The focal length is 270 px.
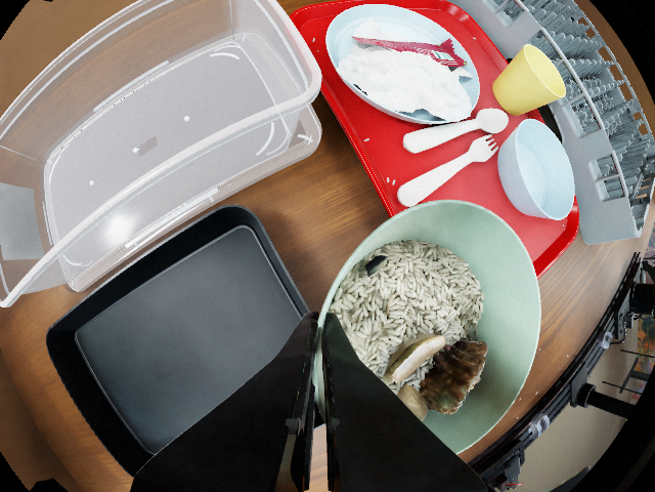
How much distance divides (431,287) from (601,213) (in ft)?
1.209

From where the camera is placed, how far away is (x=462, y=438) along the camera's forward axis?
0.097 m

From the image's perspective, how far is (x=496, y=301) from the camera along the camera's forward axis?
129 millimetres

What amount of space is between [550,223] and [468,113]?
19.0 cm

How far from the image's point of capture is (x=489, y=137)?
0.856ft

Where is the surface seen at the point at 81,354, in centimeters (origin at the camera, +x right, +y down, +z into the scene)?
(-27.0, 11.9, 18.6)

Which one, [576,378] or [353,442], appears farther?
[576,378]

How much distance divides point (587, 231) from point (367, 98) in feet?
1.270

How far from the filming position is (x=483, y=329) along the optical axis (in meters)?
0.136

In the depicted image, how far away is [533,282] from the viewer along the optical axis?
0.348ft

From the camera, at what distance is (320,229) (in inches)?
9.17

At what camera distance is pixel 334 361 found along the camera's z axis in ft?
0.194

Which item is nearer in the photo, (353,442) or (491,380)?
(353,442)

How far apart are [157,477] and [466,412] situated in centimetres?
14.5

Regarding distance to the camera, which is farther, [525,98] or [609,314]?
[609,314]

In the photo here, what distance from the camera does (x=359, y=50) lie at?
230mm

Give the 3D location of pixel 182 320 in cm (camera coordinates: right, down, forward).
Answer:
(-13.0, 6.7, 20.9)

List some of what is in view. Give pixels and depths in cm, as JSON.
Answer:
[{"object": "light blue empty bowl", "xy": [537, 183], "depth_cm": 26.6}, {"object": "brown chunk", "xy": [447, 376], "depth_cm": 10.8}, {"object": "yellow cup", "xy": [526, 90], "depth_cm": 21.1}]
